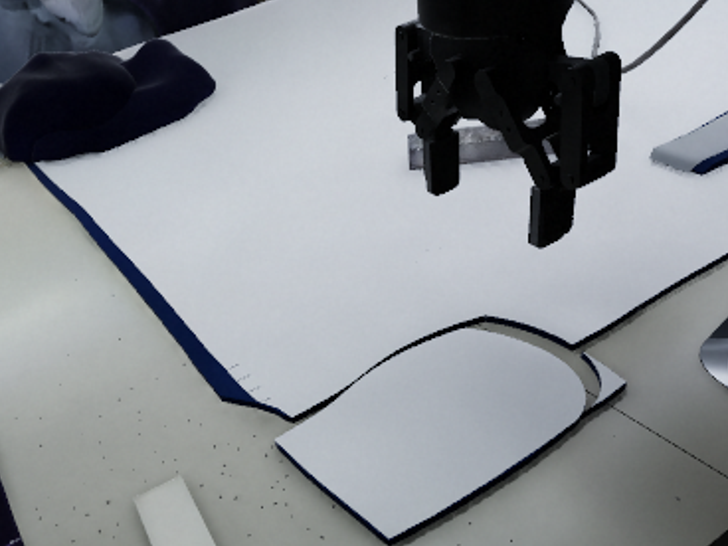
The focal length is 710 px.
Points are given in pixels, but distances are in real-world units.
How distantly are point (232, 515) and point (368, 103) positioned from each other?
3.094 feet

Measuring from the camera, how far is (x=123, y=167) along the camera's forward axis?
1315 millimetres

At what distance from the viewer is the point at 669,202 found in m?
0.979

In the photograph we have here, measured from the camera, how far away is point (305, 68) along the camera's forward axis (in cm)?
162.1

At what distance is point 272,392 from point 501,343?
0.251 meters

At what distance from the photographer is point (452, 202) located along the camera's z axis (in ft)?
3.439

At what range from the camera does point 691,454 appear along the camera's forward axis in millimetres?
655

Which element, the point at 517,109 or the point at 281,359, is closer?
the point at 517,109

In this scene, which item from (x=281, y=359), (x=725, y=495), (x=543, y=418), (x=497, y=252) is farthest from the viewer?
(x=497, y=252)

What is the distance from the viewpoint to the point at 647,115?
1.193 metres

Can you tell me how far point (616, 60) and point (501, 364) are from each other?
0.450 meters

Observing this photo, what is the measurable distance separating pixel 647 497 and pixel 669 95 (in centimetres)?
81.1

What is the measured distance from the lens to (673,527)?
0.595m

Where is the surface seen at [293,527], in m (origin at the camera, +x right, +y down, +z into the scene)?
(-0.063, 0.229, 0.620)

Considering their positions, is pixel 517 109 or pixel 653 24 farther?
pixel 653 24

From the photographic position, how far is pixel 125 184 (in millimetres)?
1245

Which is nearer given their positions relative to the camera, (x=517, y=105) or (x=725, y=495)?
(x=517, y=105)

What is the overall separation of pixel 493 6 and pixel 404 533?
1.387ft

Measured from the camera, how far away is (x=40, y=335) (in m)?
0.909

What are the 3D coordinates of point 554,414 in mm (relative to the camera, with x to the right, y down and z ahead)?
(177, 135, 694)

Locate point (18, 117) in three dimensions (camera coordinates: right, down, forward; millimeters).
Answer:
(-702, -318, 1393)

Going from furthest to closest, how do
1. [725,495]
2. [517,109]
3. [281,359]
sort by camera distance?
[281,359]
[725,495]
[517,109]

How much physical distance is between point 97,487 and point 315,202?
0.566 metres
